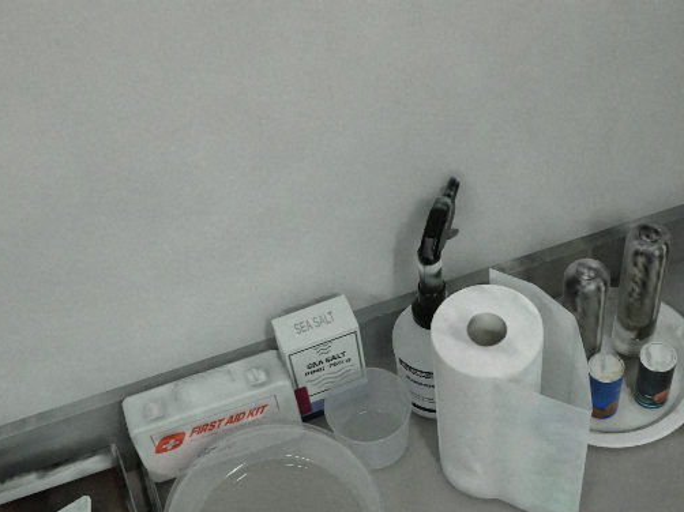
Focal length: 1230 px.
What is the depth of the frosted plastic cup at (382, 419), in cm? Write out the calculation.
Real size ~ 11.6 cm
Edge pixels: (337, 378), (407, 443)
Apparent size = sqrt((407 - 337)**2 + (443 - 378)**2) = 96 px
Distance from the camera = focal length * real size / apparent size = 1230 * 11.6 / 96 = 148.6 cm
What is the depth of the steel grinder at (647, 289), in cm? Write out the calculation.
Real size ~ 5.1 cm
Edge pixels: (618, 284), (663, 293)
Apparent size = sqrt((663 - 618)**2 + (293 - 284)**2) = 46 px
Distance from the camera = focal length * real size / apparent size = 1230 * 5.1 / 46 = 136.4 cm
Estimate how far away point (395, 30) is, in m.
1.163
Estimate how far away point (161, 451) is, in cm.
148.2
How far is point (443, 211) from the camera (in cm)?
131.1
